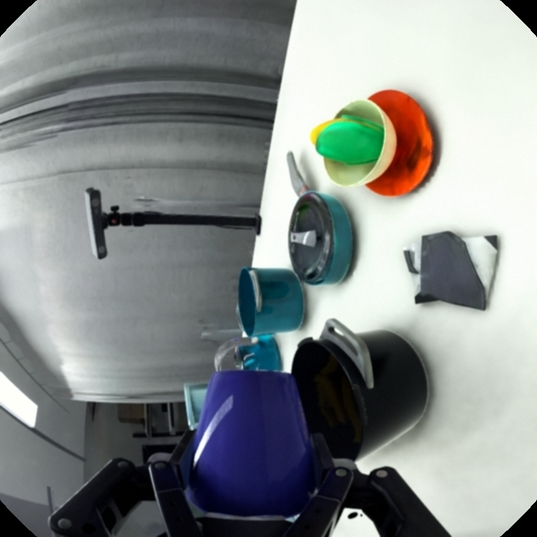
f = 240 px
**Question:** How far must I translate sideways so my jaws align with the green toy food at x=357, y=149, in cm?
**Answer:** 8.0 centimeters to the right

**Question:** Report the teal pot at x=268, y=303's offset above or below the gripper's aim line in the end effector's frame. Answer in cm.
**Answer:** 7.8 centimeters up

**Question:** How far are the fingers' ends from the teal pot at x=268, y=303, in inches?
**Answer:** 8.7 inches

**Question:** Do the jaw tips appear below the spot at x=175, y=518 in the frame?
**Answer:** no

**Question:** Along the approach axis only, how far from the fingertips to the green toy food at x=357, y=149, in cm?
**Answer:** 2.3 centimeters

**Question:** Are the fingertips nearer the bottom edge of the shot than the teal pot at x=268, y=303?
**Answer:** yes

